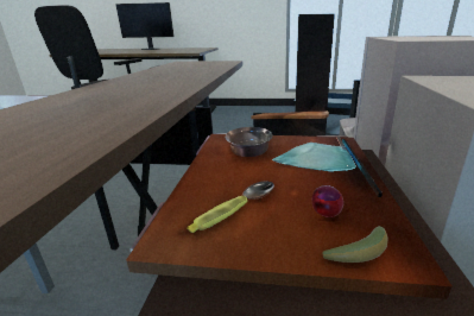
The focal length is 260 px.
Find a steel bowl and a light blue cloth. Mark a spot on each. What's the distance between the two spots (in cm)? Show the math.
Steel bowl: at (240, 141), depth ≈ 58.9 cm
Light blue cloth: at (310, 151), depth ≈ 53.6 cm
Difference across the image ≈ 15.2 cm
Depth difference = 58.9 − 53.6 = 5.3 cm
Distance = √(difference across the image² + depth difference²) = √(15.2² + 5.3²) = 16.1 cm
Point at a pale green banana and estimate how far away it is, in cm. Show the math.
Location: (371, 244)
Edges: (334, 261), (387, 237)
Apparent span = √((387 − 334)² + (261 − 237)²) = 58 px
True span ≈ 6.6 cm
Distance from the camera = focal length × true span ÷ apparent span = 260 × 6.6 ÷ 58 = 29.6 cm
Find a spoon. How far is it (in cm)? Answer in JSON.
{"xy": [267, 188], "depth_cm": 41.2}
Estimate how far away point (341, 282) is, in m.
0.270
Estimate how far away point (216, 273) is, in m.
0.285
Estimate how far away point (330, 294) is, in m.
0.271
